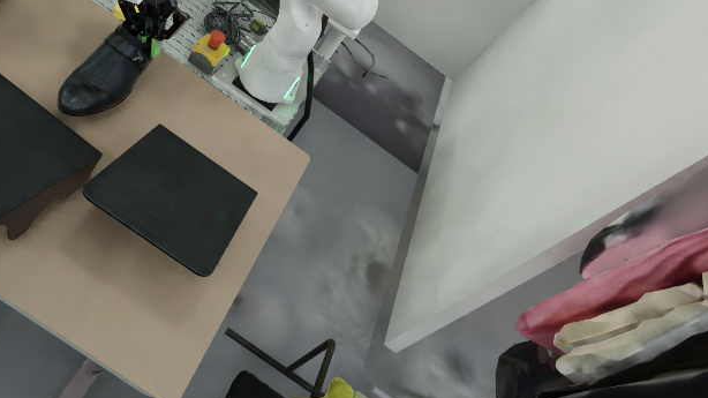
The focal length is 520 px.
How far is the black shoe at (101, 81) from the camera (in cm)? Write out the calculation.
Actual span ≈ 18.2 cm
Opposite edges: (70, 115), (141, 41)
Apparent span = sqrt((141 - 70)^2 + (115 - 41)^2) = 103 px
Distance from the camera = focal length * actual span / apparent span = 520 * 18.2 / 103 = 91.9 cm
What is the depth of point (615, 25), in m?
2.067
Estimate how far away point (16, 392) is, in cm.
139.2
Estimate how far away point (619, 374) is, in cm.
112.3
